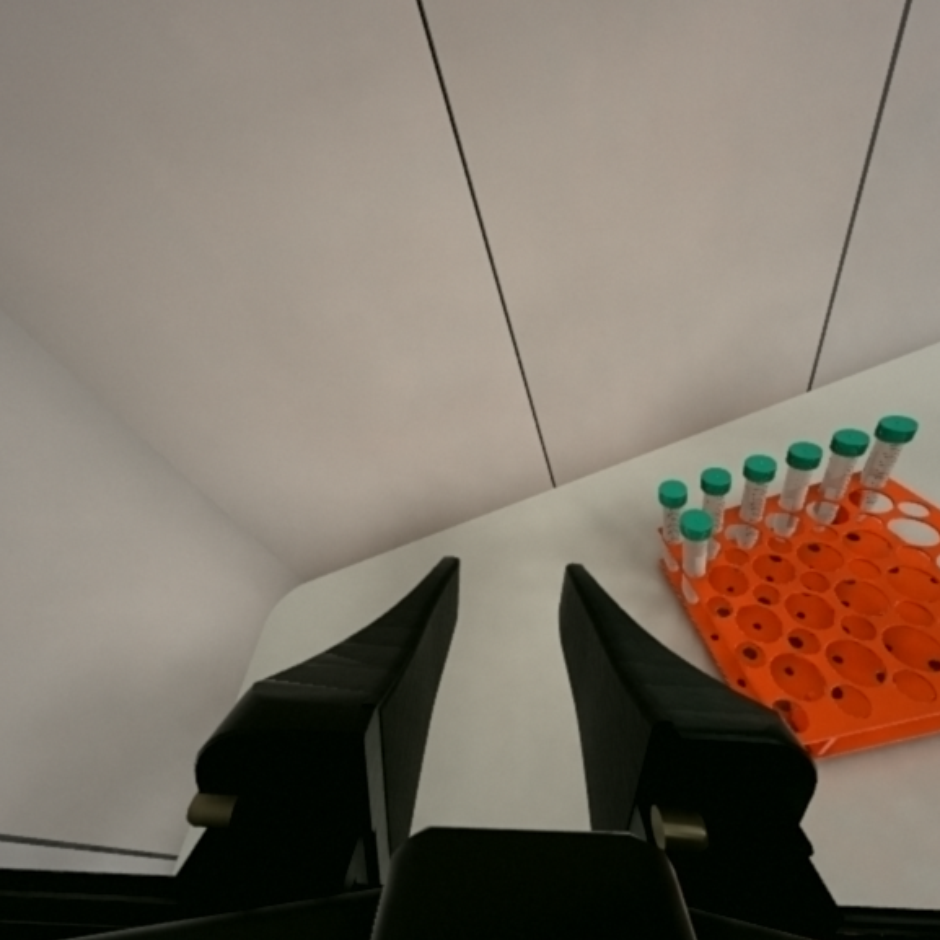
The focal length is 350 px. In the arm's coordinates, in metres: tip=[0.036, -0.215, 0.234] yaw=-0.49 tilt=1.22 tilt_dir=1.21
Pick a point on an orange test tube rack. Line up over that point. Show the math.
Orange test tube rack: pixel (872, 595)
Going straight down, the gripper lands at: (600, 764)
Offset right in the image: about 0.241 m
Offset up in the image: about 0.103 m
Image right, in the arm's axes = (cos(yaw), sin(yaw)) = (cos(-0.49), sin(-0.49)) = (0.882, -0.471)
Image up, in the arm's axes = (-sin(yaw), cos(yaw)) = (0.471, 0.882)
Move = offset right * image right + offset up * image up = 0.241 * (0.882, -0.471) + 0.103 * (0.471, 0.882) = (0.261, -0.023) m
New position = tip + move = (0.036, -0.215) + (0.261, -0.023) = (0.297, -0.238) m
Distance to move = sqrt(0.261^2 + (-0.023)^2) = 0.262 m
Already lined up (within 0.02 m)? 0.262 >= 0.02, so no
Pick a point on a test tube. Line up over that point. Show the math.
Test tube: pixel (872, 470)
Going straight down, the gripper lands at: (600, 764)
Offset right in the image: about 0.270 m
Offset up in the image: about 0.177 m
Image right, in the arm's axes = (cos(yaw), sin(yaw)) = (cos(-0.49), sin(-0.49)) = (0.882, -0.471)
Image up, in the arm's axes = (-sin(yaw), cos(yaw)) = (0.471, 0.882)
Move = offset right * image right + offset up * image up = 0.270 * (0.882, -0.471) + 0.177 * (0.471, 0.882) = (0.322, 0.029) m
New position = tip + move = (0.036, -0.215) + (0.322, 0.029) = (0.358, -0.186) m
Distance to move = sqrt(0.322^2 + 0.029^2) = 0.323 m
Already lined up (within 0.02 m)? 0.323 >= 0.02, so no
